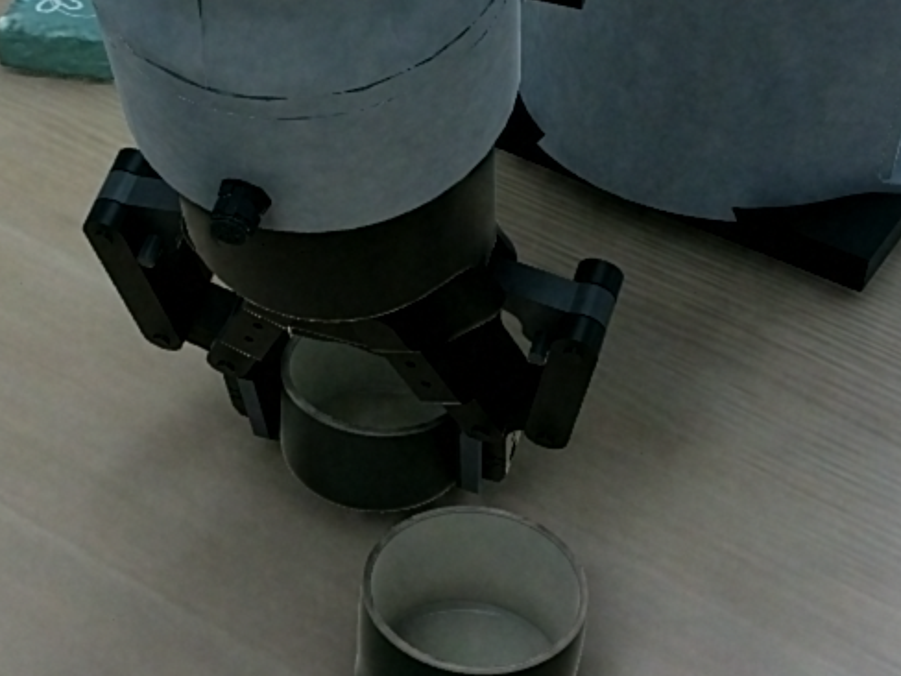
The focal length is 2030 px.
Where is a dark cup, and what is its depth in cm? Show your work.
Pixel: (423, 667)
Endpoints: (358, 623), (581, 651)
Span in the image = √((581 - 358)² + (651 - 623)²) = 225 px
Actual span ≈ 5.6 cm
Distance from the camera = focal length · actual span / span in the image = 2030 · 5.6 / 225 = 50.5 cm
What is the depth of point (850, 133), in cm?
67.7
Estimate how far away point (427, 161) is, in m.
0.41
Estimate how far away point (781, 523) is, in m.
0.59
